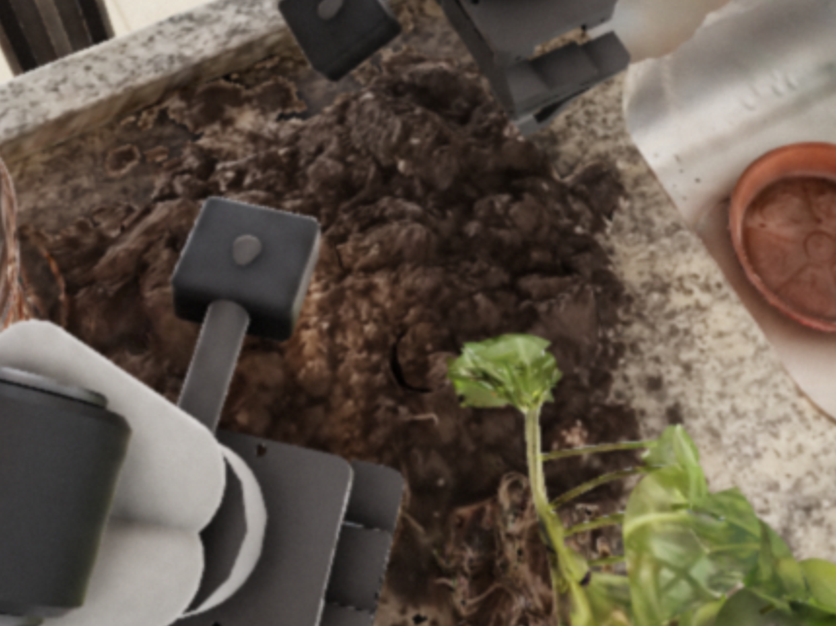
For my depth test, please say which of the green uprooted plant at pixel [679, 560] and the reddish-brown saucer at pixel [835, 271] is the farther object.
the reddish-brown saucer
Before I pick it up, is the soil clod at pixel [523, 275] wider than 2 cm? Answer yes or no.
yes
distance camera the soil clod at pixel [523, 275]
around 64 cm
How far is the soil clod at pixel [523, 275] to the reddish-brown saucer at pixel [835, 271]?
around 32 cm
